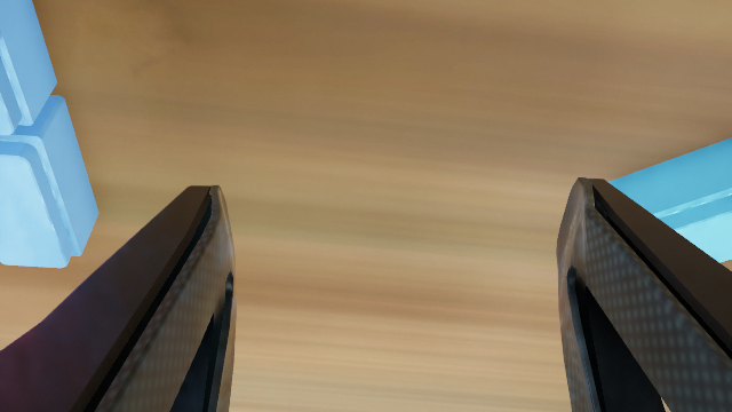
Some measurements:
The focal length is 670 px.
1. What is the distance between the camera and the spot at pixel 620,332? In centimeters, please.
6.9 cm.
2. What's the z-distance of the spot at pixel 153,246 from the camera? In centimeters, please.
7.1 cm.
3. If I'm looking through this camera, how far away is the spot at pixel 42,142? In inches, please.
5.8 in.
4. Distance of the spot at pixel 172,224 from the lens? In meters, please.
0.076 m.
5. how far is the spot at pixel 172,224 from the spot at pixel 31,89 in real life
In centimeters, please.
8.6 cm.
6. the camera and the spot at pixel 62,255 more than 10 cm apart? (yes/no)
Yes.
